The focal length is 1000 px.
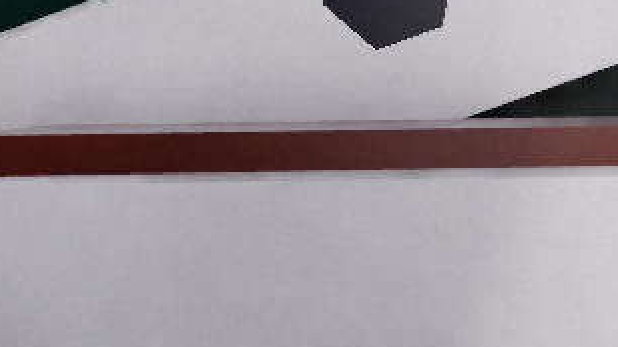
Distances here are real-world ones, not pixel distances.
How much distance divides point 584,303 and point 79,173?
4.3cm

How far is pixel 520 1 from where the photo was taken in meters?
0.099

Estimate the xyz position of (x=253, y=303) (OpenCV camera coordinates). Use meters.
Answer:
(-0.005, 0.011, 0.083)

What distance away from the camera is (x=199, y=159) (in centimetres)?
8.3

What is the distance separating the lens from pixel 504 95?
0.100m

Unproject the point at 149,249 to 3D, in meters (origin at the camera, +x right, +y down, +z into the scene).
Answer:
(-0.013, 0.006, 0.083)

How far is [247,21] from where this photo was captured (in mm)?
101

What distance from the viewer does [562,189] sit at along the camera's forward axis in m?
0.080

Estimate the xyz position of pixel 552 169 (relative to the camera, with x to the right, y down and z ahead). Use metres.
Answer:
(0.020, 0.000, 0.080)

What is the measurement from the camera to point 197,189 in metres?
0.082

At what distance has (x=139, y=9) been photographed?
10.2 cm

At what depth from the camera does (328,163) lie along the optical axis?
82 millimetres

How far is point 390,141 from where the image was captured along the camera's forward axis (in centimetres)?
8.1
